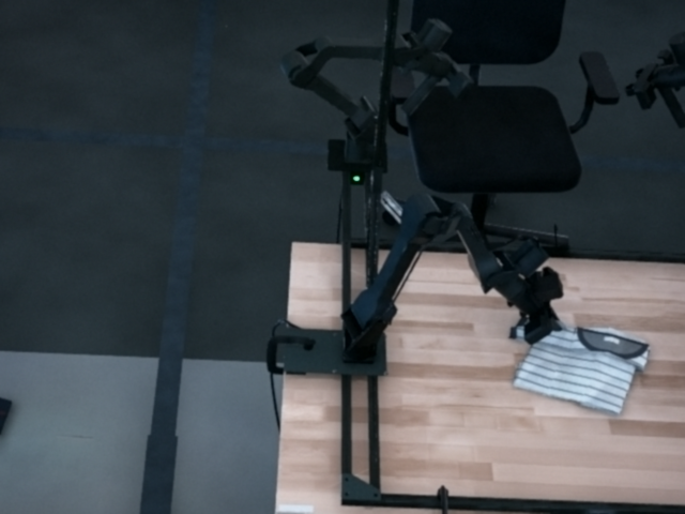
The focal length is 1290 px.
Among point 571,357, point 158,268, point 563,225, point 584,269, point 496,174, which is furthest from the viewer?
point 563,225

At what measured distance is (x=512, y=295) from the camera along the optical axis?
8.943 ft

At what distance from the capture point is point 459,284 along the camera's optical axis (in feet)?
9.614

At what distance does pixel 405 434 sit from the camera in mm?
2584

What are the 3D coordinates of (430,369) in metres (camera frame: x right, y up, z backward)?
(0.186, -0.238, -2.722)

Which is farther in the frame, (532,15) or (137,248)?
(137,248)

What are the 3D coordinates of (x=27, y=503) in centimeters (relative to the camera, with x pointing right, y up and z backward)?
(-80.9, -63.3, -332.2)

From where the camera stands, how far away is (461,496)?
2449mm

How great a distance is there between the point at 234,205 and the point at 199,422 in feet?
3.140

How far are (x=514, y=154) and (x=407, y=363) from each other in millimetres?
1168

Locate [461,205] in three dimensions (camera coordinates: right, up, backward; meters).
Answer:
(0.236, 0.102, -2.554)

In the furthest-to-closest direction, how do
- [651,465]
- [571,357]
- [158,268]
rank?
[158,268]
[571,357]
[651,465]

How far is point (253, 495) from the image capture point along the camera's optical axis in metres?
3.385

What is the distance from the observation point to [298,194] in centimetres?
434.7

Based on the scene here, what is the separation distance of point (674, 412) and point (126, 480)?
57.96 inches

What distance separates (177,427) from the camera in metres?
3.544

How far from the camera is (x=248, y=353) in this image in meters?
3.772

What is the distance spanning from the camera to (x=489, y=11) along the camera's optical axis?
12.529ft

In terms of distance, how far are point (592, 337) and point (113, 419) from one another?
1.422 meters

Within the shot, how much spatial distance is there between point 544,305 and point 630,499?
458mm

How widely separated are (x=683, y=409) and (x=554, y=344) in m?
0.299

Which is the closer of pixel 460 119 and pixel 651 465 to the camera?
pixel 651 465

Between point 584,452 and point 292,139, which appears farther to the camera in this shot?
point 292,139
